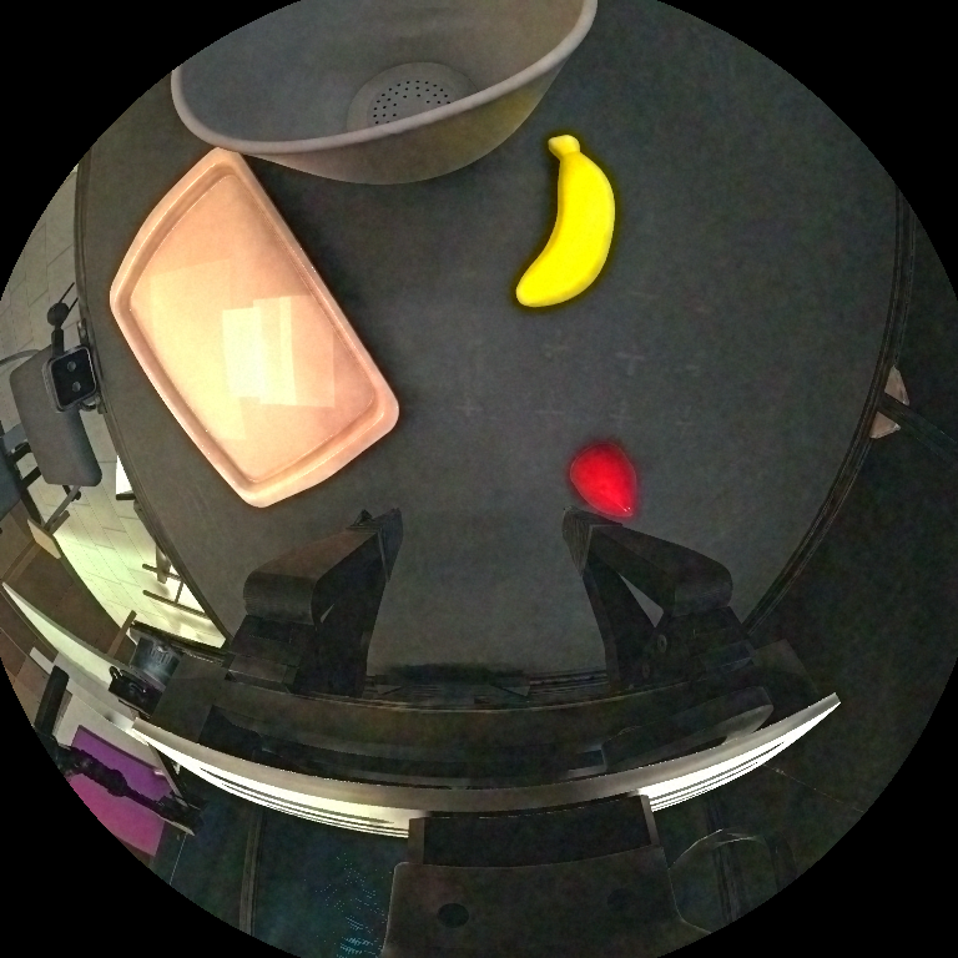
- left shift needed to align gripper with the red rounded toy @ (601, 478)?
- No
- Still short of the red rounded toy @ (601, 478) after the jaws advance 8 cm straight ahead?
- No
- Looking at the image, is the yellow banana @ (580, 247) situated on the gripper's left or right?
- Right
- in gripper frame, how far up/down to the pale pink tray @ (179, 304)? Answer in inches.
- 4.3 in up
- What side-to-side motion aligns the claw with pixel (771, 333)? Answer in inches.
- 8.3 in to the right
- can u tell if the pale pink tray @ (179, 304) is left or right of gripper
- Left
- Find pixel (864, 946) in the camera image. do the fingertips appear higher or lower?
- Higher
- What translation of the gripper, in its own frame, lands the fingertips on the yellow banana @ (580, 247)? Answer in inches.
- 1.8 in to the right / 4.4 in up / 1.7 in forward
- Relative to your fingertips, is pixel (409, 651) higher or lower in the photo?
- Lower
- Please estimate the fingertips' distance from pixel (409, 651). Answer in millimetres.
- 288 mm
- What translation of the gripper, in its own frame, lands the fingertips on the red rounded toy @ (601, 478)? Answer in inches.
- 2.9 in to the right / 0.6 in down / 2.0 in forward
